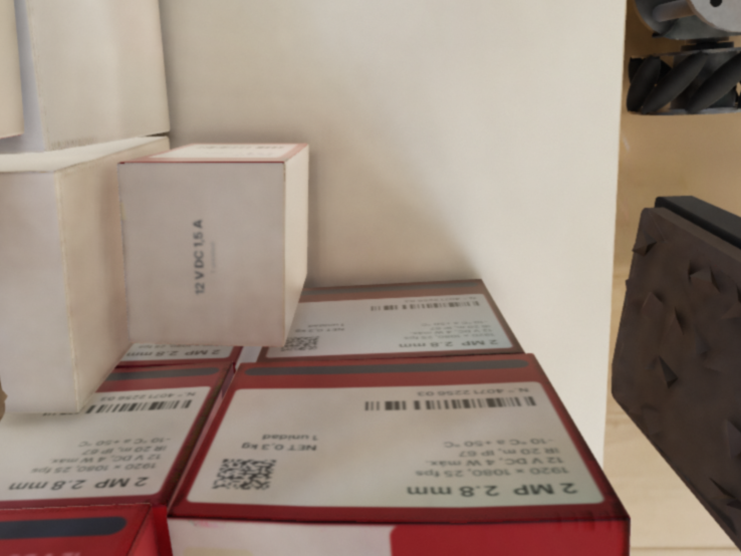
Query: How far is pixel column 409, row 511 displaced vertically from the end effector's aim, in the end effector frame? (in cm)
Result: 7.0 cm down
Query: What's the forward offset of pixel column 326, row 507 from the fingertips along the tool axis? (in cm)
Result: About 5.1 cm
Query: how far the small white box at column 208, row 242 from gripper fingers
(in cm)
Result: About 14.9 cm
Query: If I wanted my jaws lined up with pixel column 409, row 511, how far would I slide sideways? (in cm)
Result: 2.5 cm to the right
